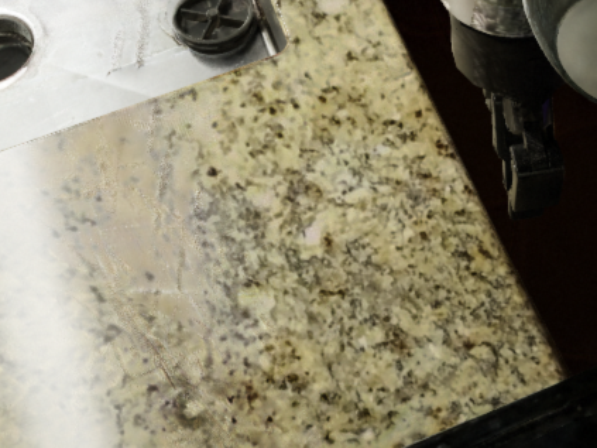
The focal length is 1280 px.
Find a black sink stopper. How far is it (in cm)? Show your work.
Location: (196, 23)
Edge pixels: (172, 19), (253, 19)
Apparent span = 253 - 172 = 81 px
Actual span ~ 8.3 cm
Distance = focal length * actual span / apparent span = 1280 * 8.3 / 81 = 131.2 cm
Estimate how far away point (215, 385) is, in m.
0.93
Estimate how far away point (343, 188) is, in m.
1.02
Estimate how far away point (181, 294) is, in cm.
97.3
